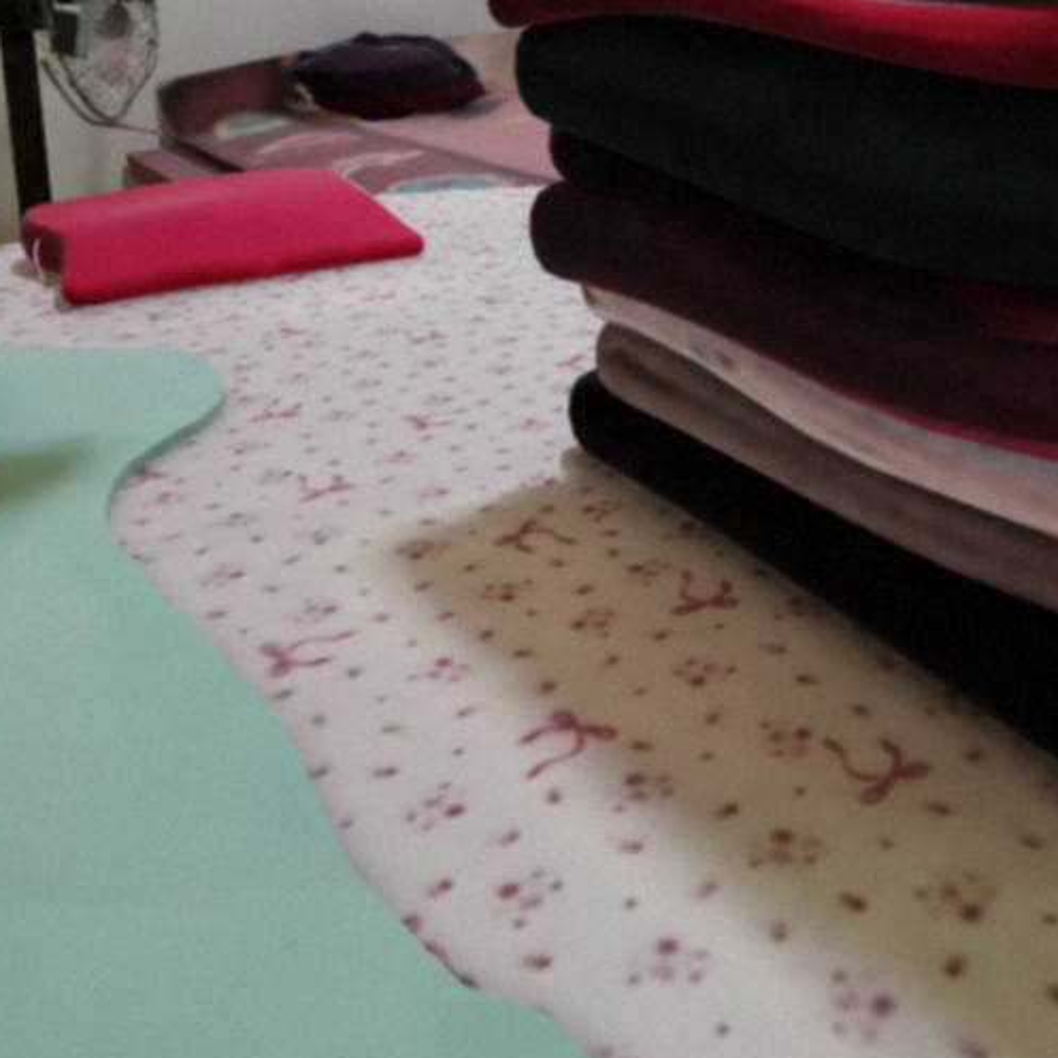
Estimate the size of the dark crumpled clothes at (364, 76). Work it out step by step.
Real size ≈ 32.9 cm
Opposite edges: (293, 76), (480, 76)
Apparent size = 480 - 293 = 187 px
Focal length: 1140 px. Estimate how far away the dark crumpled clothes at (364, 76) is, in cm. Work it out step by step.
Distance from the camera = focal length · real size / apparent size = 1140 · 32.9 / 187 = 200.6 cm
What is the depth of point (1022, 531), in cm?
30.6
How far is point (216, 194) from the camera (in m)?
0.87
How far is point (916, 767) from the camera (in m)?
0.31
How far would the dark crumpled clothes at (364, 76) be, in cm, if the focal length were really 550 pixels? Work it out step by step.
Distance from the camera = focal length · real size / apparent size = 550 · 32.9 / 187 = 96.8 cm
